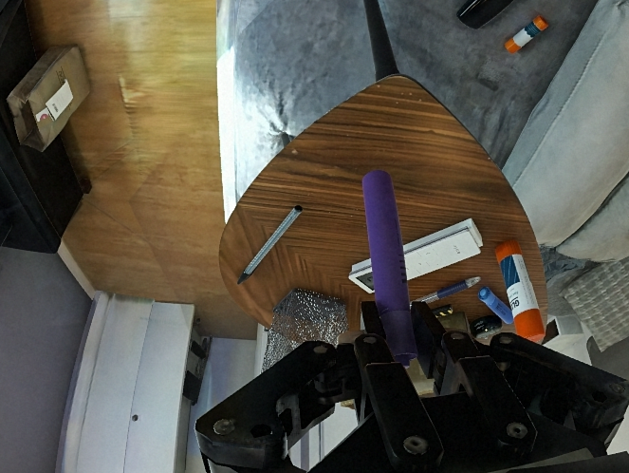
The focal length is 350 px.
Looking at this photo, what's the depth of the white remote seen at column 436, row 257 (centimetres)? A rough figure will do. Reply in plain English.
Close to 32 cm.
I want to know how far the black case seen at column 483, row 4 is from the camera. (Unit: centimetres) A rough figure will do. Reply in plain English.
It's roughly 49 cm from the lens.
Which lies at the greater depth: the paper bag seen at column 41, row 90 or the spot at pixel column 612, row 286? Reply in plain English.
The spot at pixel column 612, row 286 is further away.
